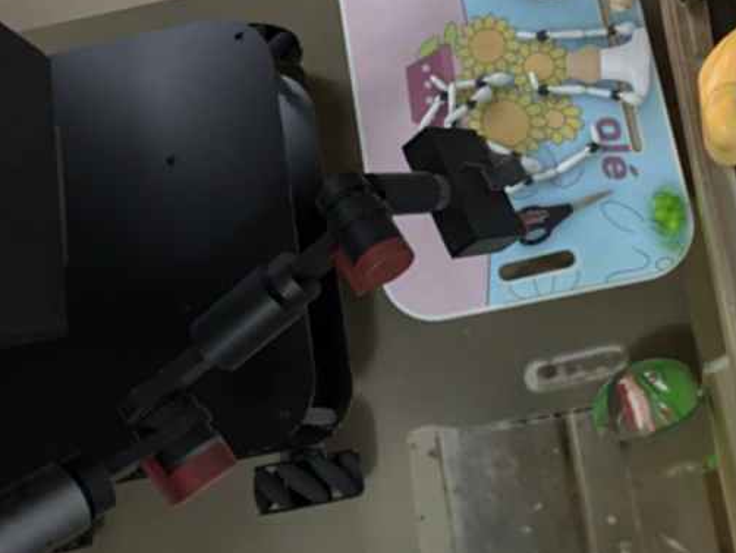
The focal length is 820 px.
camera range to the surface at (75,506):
75 cm
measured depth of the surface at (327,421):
111 cm
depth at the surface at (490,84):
107 cm
